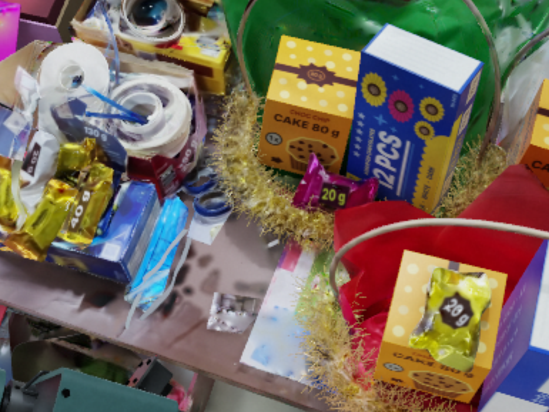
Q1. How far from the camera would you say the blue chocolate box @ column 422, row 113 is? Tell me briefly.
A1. Maybe 72.0 cm.

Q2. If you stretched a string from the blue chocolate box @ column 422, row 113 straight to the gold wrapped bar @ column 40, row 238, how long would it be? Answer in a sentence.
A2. It comes to 39.7 cm.

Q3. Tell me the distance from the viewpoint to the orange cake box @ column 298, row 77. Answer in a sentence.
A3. The orange cake box @ column 298, row 77 sits about 79.5 cm away.

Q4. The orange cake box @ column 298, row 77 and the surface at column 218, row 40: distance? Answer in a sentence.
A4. I get 17.5 cm.

